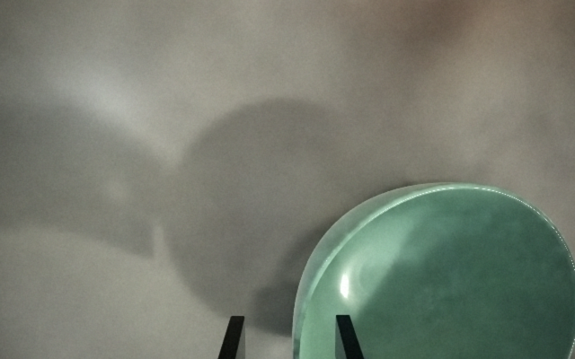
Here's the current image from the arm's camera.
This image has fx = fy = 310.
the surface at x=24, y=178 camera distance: 178 millimeters
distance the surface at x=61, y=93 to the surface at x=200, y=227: 109 millimeters
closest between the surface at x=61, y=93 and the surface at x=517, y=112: The surface at x=61, y=93
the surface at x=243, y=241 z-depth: 203 millimeters
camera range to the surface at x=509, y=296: 191 millimeters
